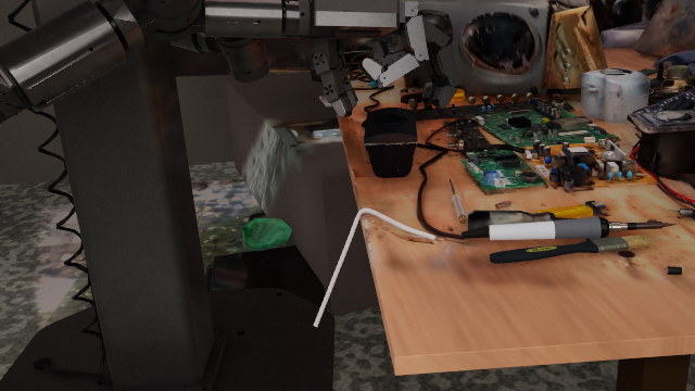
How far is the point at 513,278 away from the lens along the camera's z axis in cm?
68.4

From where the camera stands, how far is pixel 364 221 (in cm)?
83.3

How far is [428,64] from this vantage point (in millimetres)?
920

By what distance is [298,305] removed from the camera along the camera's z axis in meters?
1.339

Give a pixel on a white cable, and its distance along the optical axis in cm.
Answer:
(403,226), 78.7 cm

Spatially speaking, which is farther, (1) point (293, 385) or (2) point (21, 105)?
(1) point (293, 385)

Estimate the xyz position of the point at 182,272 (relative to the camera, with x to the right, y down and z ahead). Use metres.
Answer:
(-0.242, 0.112, 1.045)

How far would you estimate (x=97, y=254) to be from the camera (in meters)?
1.024

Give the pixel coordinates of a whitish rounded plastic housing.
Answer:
[602,86]

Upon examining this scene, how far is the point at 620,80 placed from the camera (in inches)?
43.94

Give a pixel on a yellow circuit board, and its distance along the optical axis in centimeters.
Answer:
[583,166], 91.5 centimeters

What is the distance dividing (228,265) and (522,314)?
176.9 centimetres

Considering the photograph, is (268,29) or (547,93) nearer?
(268,29)

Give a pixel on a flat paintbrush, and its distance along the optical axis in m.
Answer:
(543, 253), 0.713 m

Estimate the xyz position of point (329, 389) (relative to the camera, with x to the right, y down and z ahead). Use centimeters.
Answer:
(-2.8, 29.8, 109.5)

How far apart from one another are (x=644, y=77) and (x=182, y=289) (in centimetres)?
79.1

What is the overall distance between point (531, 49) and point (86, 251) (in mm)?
822

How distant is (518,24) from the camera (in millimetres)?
1248

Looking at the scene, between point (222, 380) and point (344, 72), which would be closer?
point (344, 72)

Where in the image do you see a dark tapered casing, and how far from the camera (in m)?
(379, 158), 0.942 m

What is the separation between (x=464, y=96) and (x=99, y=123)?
2.227ft

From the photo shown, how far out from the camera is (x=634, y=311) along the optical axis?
2.024 feet
